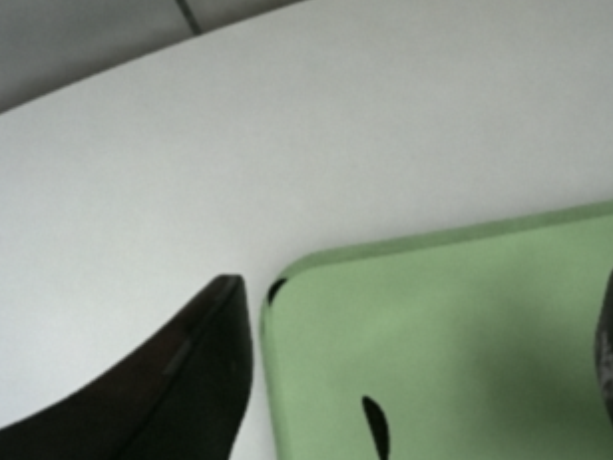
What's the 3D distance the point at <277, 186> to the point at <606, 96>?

I'd say 18 cm.

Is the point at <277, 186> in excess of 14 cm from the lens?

Yes

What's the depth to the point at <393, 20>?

Close to 33 cm.

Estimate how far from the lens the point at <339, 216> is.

Around 31 cm.

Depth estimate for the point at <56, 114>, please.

It's roughly 34 cm from the lens.

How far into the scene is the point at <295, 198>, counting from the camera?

Depth: 31 cm.

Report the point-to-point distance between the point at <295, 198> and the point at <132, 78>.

~11 cm

